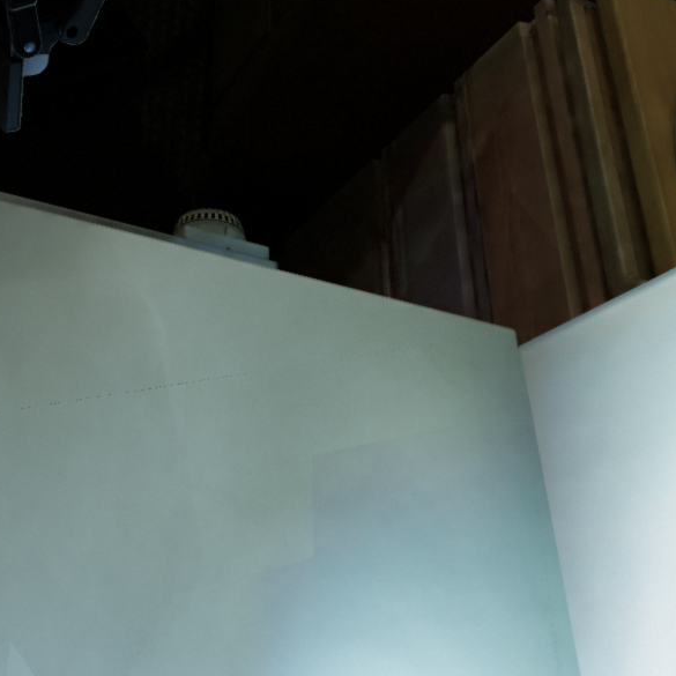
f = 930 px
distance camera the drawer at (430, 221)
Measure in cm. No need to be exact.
Depth: 113 centimeters.
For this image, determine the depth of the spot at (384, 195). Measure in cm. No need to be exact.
Looks like 126 centimeters.
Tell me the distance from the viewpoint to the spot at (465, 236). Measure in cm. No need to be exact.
Roughly 108 centimeters.
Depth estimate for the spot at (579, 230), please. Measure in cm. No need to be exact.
Maybe 91 centimeters.
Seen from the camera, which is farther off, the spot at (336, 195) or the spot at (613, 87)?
The farther one is the spot at (336, 195).
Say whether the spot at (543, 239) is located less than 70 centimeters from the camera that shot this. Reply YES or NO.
NO
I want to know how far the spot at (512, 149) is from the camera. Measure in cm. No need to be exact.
102 centimeters.
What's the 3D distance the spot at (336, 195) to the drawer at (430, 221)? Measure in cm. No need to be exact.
roughly 26 centimeters
